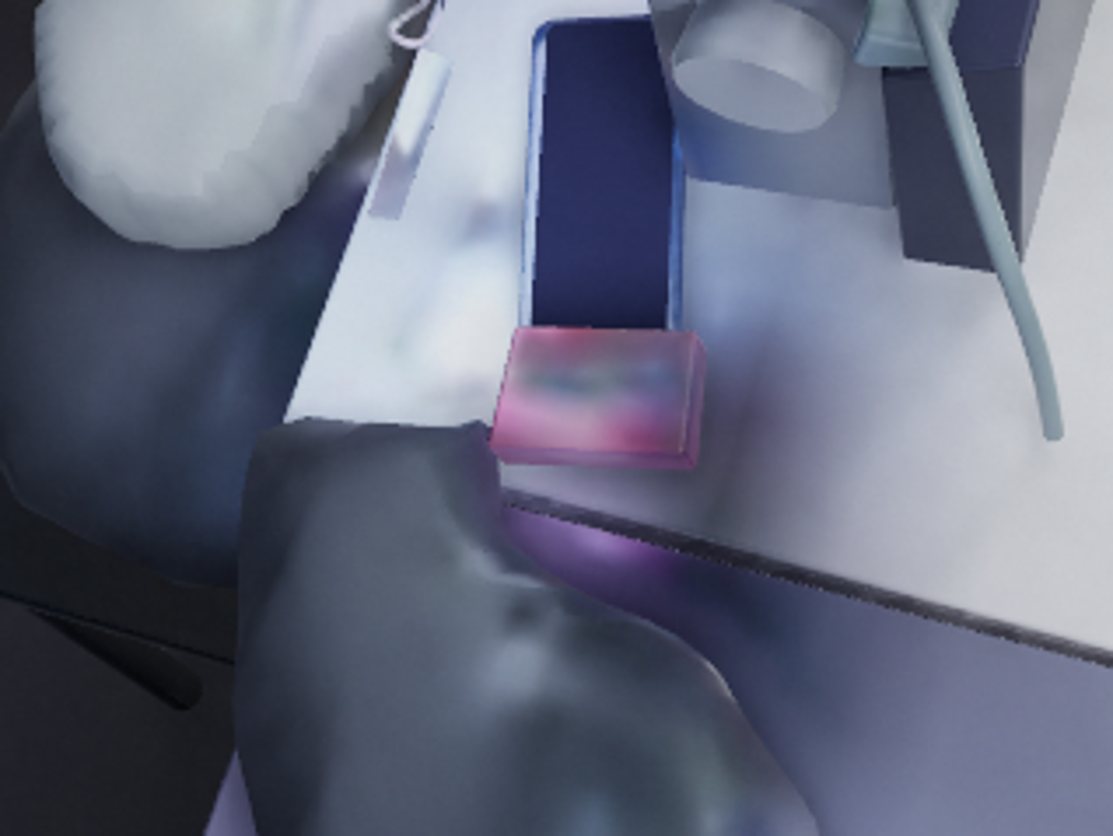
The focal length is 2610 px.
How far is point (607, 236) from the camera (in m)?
1.23
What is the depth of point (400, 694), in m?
1.12
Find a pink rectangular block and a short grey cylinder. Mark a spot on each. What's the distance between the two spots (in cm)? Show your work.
Pink rectangular block: at (554, 404), depth ~ 117.6 cm
Short grey cylinder: at (754, 36), depth ~ 104.2 cm
Offset in the image plane ~ 17.4 cm
Depth offset = 117.6 - 104.2 = 13.4 cm
Total distance = sqrt(offset in the image plane**2 + depth offset**2) = sqrt(17.4**2 + 13.4**2) = 22.0 cm
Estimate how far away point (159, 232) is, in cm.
131.3
